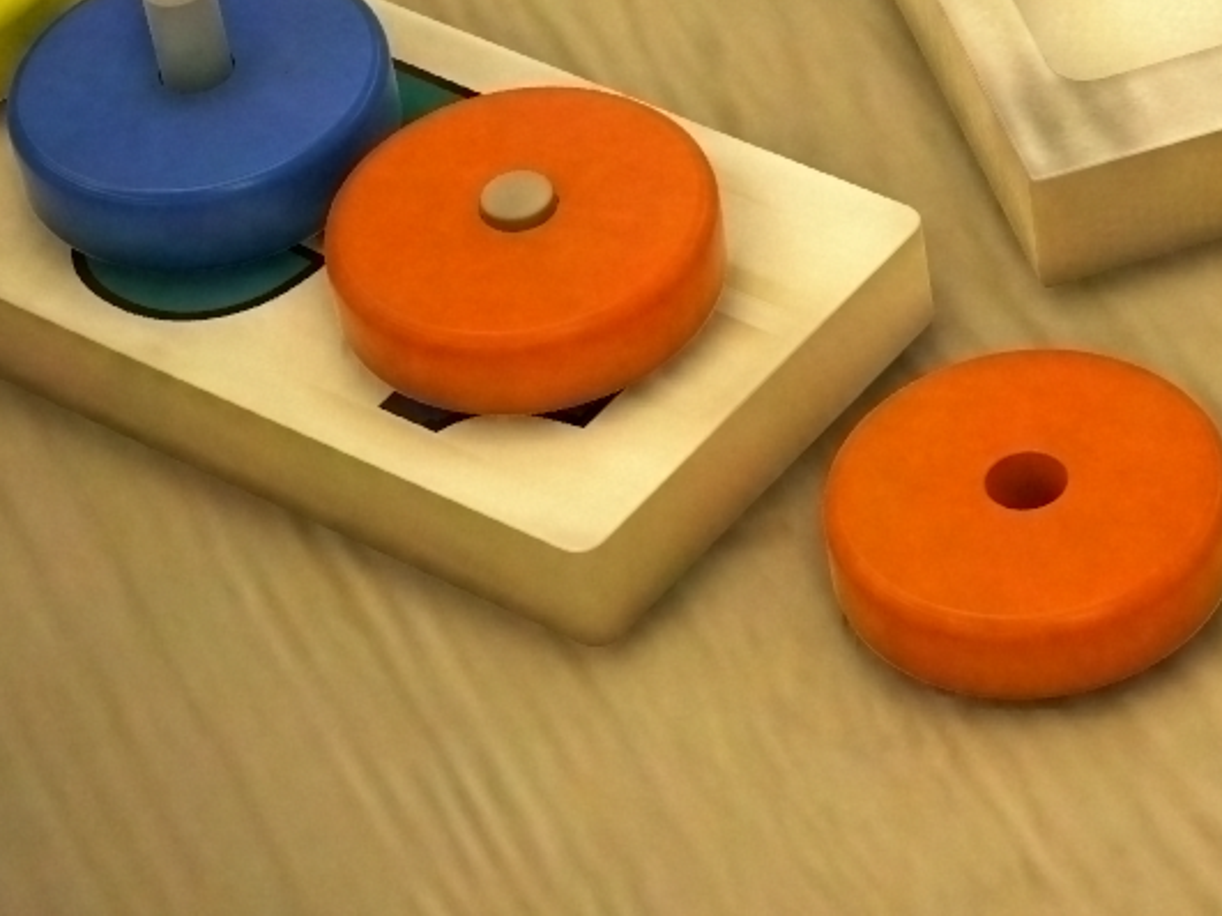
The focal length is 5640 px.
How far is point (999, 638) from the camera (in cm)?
49.6
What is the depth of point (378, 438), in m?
0.518
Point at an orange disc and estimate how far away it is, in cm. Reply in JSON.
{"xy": [624, 284], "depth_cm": 51.5}
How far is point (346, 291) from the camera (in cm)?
51.9
